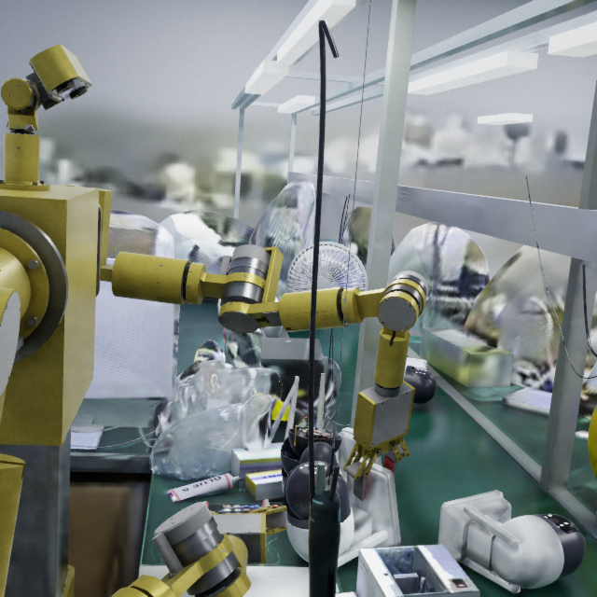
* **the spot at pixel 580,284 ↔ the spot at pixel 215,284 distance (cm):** 77
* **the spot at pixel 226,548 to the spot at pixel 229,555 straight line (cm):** 1
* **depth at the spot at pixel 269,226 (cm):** 312
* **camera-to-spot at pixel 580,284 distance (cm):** 166
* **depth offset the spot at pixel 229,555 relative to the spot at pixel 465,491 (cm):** -87
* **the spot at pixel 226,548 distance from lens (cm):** 84
